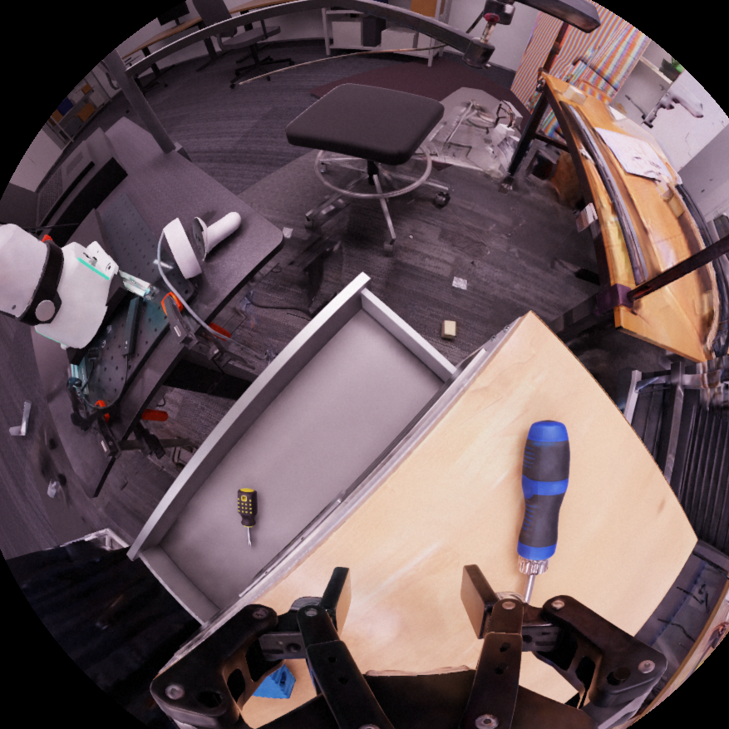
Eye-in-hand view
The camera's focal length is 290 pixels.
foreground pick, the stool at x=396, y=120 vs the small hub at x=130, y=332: small hub
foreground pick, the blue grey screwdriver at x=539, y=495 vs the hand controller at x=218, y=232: blue grey screwdriver
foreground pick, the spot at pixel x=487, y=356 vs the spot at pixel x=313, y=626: spot at pixel x=313, y=626
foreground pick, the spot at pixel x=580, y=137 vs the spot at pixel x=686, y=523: spot at pixel x=686, y=523
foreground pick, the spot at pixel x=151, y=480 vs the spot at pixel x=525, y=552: spot at pixel x=525, y=552
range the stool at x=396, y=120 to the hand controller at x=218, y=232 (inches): 30.7
